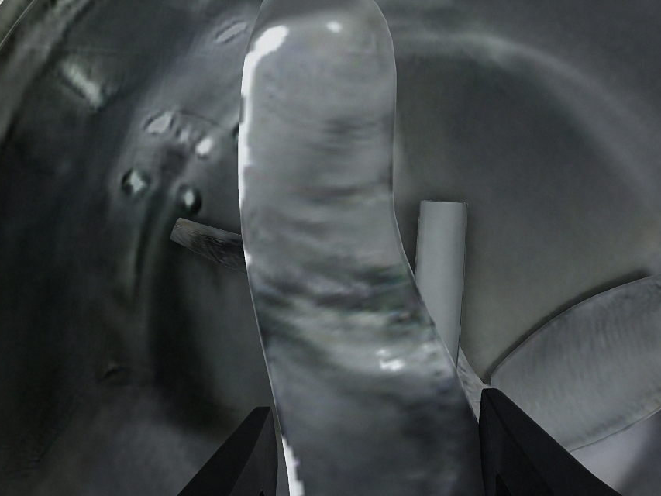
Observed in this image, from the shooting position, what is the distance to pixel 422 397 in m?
0.111

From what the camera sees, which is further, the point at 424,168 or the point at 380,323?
the point at 424,168

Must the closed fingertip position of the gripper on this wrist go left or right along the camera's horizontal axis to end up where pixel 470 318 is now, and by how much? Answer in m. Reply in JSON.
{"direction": "right", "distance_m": 0.044}

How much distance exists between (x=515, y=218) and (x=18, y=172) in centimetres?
16.7

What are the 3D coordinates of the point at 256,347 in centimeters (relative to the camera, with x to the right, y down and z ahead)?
(-2.8, 3.8, 22.3)

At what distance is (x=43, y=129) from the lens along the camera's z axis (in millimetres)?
171

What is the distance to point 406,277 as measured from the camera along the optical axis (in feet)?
0.378

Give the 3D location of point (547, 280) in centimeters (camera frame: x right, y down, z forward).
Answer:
(8.1, 1.2, 21.6)

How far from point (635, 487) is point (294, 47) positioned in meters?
0.193

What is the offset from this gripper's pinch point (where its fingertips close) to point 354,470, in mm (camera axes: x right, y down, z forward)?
(-4, 8, -3)

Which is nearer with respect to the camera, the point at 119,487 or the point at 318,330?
the point at 318,330

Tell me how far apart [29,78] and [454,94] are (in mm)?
146

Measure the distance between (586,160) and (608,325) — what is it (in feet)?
0.206

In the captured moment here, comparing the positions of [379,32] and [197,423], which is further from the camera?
[197,423]

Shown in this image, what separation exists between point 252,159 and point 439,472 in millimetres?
70

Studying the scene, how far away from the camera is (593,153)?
21.9 cm

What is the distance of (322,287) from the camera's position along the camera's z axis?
0.375ft

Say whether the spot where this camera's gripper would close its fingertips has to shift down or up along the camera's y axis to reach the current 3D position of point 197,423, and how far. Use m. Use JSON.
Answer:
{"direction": "down", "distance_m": 0.033}

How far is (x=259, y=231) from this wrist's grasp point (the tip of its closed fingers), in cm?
4.3

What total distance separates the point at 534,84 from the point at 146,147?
0.488 feet

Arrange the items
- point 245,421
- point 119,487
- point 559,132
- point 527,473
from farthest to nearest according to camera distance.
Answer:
point 559,132 > point 119,487 > point 245,421 > point 527,473

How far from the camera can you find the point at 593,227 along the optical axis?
0.711 ft

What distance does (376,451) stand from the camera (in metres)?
0.109

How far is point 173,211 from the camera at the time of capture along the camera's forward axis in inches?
8.99

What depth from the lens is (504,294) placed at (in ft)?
0.712

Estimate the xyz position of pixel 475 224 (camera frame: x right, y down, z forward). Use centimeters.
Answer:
(5.5, -0.9, 22.0)

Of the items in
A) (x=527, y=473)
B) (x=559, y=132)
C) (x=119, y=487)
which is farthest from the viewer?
(x=559, y=132)
